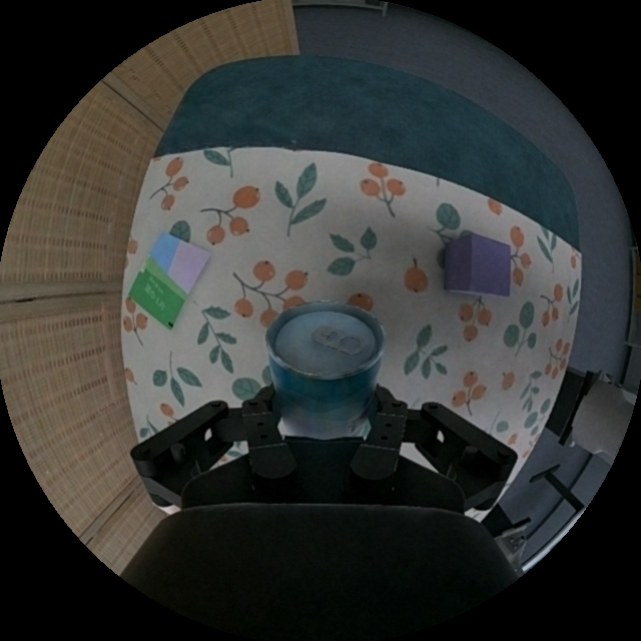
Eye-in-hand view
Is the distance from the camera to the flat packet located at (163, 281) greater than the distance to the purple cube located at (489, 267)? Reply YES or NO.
YES.
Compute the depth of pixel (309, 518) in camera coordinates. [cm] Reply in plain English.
1.9 cm, roughly.
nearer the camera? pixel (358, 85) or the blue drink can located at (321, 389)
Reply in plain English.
It looks like the blue drink can located at (321, 389) is nearer.
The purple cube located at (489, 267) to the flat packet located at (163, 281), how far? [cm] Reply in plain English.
About 34.1 cm.
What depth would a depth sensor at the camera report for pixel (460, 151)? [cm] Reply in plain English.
18.6 cm or so.
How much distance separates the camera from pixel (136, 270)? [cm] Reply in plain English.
Depth: 22.2 cm.
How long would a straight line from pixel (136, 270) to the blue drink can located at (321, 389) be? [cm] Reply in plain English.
29.4 cm or so.
